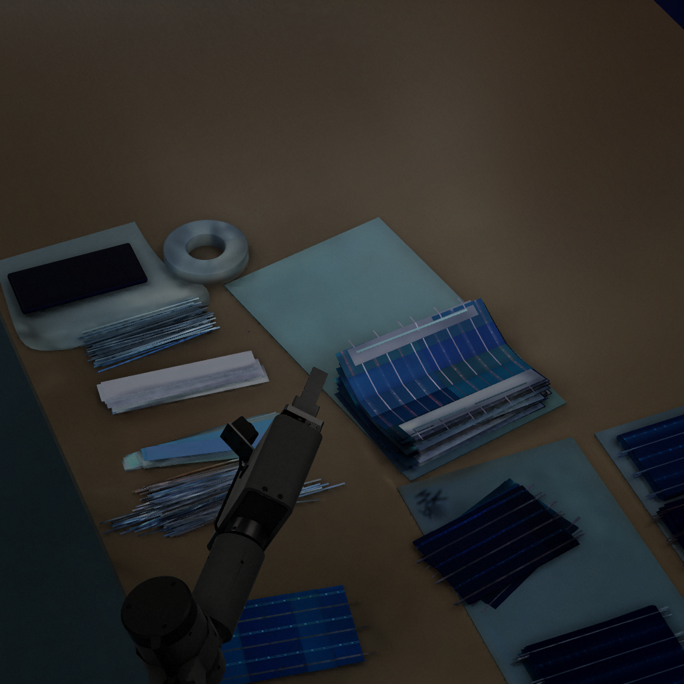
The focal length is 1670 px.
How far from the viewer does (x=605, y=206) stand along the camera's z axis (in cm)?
240.3

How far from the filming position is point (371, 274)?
2.287 m

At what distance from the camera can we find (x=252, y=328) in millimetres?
2213

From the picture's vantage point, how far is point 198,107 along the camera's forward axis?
8.435 ft

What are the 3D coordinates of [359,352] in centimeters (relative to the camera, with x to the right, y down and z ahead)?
(2.2, 1.3, 211.2)

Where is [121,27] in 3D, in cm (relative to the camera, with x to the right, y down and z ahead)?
(-36.2, -51.5, 272.9)

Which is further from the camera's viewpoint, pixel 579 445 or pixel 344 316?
pixel 344 316

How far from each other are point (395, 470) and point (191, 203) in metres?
0.586

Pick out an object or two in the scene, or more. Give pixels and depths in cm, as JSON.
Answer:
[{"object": "tape roll", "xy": [186, 269], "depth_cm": 226.3}, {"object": "pale blue-gray mat", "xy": [589, 594], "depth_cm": 189.4}, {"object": "white strips", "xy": [169, 385], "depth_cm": 212.3}, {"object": "loose silver strips", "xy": [193, 309], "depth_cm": 222.4}, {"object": "flat black slab", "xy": [37, 286], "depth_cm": 224.6}]

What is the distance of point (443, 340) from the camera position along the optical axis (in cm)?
214.8

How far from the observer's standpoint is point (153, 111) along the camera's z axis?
2.563 meters

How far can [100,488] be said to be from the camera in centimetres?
200.7

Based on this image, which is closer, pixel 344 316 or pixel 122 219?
pixel 344 316

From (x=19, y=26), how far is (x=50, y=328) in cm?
74.2

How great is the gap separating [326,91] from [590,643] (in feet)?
3.613

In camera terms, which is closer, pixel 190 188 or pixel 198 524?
pixel 198 524

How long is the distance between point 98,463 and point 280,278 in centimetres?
40.0

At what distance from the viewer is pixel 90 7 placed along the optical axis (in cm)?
277.3
